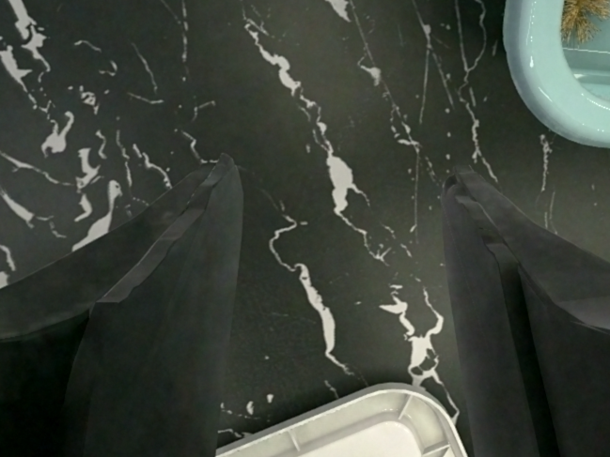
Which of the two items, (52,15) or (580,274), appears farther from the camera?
(52,15)

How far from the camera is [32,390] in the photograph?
0.066 m

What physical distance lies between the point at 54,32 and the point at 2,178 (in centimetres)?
7.4

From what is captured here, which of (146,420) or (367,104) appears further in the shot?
(367,104)

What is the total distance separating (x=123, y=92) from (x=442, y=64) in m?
0.150

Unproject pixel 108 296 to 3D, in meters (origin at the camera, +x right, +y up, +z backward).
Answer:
(-0.021, -0.007, -0.083)

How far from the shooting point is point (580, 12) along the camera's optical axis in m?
0.325

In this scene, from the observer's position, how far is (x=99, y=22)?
35.2 cm

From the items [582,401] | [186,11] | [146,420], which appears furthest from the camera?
[186,11]

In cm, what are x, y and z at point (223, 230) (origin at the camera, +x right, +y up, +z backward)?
(-1.4, 0.0, -13.3)

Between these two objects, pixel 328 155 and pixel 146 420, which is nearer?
pixel 146 420

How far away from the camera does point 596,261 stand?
0.293 feet

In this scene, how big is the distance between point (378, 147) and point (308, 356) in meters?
0.112

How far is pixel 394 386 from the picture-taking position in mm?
364

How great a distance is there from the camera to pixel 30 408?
0.066 meters

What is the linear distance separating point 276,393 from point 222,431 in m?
0.036

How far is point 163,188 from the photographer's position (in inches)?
14.40

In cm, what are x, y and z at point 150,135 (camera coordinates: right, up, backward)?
(-7.3, 4.4, -36.1)

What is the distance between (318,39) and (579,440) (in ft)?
0.983

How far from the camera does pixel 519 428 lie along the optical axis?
3.41 inches

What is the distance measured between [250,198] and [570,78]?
0.192m

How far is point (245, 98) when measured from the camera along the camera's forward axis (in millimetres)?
355

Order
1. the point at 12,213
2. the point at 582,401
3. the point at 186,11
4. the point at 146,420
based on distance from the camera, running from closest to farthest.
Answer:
the point at 582,401 < the point at 146,420 < the point at 186,11 < the point at 12,213
